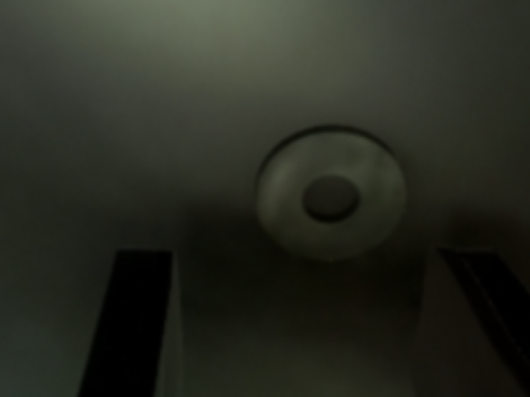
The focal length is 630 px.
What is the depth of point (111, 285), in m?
0.062
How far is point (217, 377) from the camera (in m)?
0.099
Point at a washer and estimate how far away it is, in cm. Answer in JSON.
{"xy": [289, 213], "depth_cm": 7.9}
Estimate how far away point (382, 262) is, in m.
0.087
